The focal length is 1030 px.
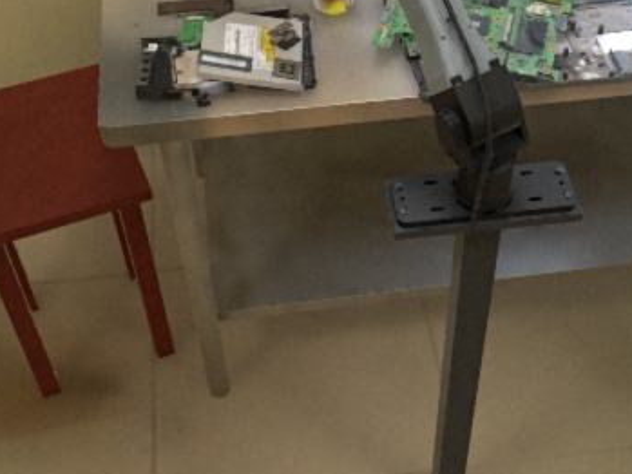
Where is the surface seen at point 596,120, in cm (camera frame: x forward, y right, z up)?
(200.5, 55.2, 23.0)

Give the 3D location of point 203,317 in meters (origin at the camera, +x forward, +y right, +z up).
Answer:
(1.673, -0.180, -0.129)

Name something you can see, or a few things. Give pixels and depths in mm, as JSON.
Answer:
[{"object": "small stool", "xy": [24, 140], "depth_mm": 1592}]

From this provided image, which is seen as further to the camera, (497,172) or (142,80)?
(142,80)

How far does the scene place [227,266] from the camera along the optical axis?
179.5 cm

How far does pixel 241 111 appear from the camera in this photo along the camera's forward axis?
126.2 centimetres

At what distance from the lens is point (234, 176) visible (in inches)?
76.25

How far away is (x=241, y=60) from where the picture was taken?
1.278 m

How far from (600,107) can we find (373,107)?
0.906 metres

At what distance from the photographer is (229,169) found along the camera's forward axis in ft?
6.397

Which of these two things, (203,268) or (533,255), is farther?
(533,255)

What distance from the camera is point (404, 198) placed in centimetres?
113.7

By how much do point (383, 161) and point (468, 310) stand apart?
2.355ft

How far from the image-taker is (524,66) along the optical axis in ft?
4.181

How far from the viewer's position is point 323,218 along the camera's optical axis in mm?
1861

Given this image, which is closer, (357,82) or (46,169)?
(357,82)

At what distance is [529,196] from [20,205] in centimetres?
75.6

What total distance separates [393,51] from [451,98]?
0.303 metres
